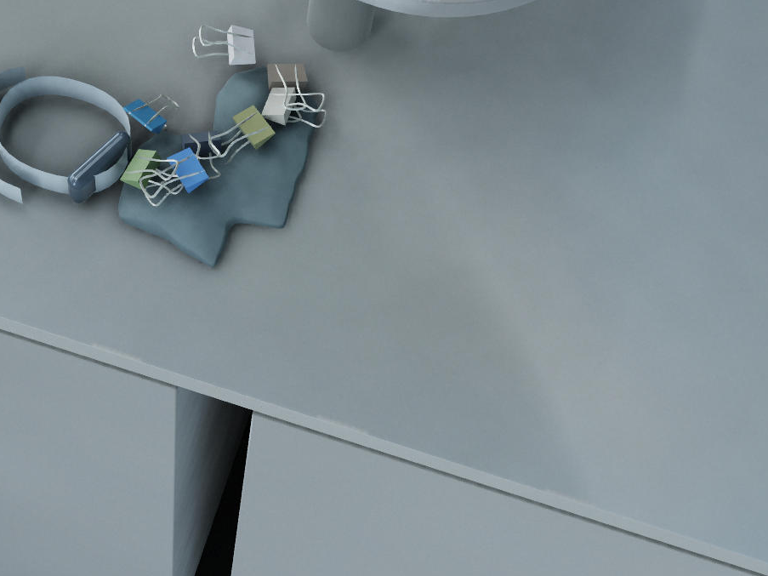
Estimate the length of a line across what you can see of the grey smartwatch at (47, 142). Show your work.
Physical size ≈ 5.4 cm
Opposite edges: (36, 185), (64, 77)
Apparent size = √((64 - 36)² + (185 - 77)²) = 112 px
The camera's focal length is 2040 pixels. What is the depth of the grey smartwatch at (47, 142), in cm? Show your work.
Distance from the camera = focal length · physical size / apparent size = 2040 · 5.4 / 112 = 98.4 cm
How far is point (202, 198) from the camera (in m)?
0.97
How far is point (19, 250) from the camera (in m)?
0.97
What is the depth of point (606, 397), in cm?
96.0
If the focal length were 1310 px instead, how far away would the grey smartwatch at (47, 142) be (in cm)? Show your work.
Distance from the camera = focal length · physical size / apparent size = 1310 · 5.4 / 112 = 63.2 cm
